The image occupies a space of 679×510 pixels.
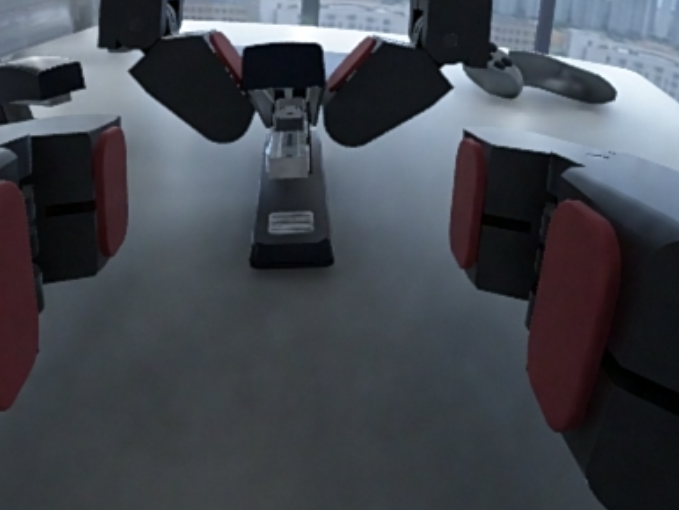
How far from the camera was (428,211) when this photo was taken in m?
0.250

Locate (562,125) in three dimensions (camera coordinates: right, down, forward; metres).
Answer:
(0.168, -0.093, 0.384)

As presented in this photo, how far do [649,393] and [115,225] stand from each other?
131mm

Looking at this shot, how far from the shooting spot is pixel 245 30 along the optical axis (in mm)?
632

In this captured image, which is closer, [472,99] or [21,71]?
[21,71]

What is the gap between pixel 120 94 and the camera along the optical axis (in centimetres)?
37.9

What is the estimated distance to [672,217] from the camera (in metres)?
0.062

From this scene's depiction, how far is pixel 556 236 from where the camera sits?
0.087m

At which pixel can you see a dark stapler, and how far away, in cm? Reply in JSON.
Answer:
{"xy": [282, 83], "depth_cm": 17.5}

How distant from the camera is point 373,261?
0.695ft

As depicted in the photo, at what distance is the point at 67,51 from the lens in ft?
1.676

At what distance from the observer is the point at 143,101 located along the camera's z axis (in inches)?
14.41

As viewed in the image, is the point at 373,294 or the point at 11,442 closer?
the point at 11,442

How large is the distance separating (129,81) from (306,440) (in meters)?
0.369

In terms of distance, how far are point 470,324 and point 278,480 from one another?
0.087 m

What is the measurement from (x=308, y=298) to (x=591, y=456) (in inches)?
5.06

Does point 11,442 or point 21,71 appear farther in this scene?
point 21,71

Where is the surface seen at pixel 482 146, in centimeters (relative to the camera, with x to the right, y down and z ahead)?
(3.7, -2.7, 13.8)
